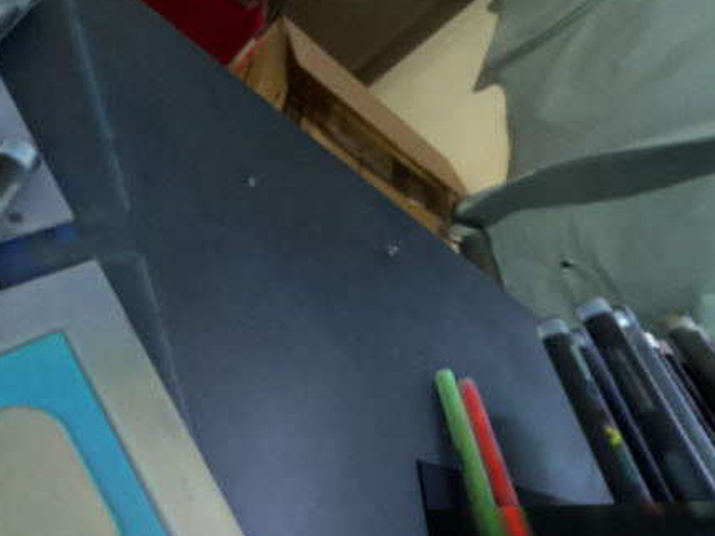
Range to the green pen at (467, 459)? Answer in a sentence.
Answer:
In this image, the depth of the green pen at (467, 459) is roughly 8.7 inches.
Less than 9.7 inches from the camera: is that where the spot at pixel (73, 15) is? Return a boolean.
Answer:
True
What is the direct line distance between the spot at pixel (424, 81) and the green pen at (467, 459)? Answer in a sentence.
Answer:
The spot at pixel (424, 81) and the green pen at (467, 459) sit about 51.6 inches from each other.
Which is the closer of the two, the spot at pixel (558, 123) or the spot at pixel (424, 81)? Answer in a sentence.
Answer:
Comparing how far the spot at pixel (558, 123) and the spot at pixel (424, 81) are from the camera, the nearer is the spot at pixel (558, 123).
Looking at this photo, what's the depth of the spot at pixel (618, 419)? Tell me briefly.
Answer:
The depth of the spot at pixel (618, 419) is 8.0 inches.
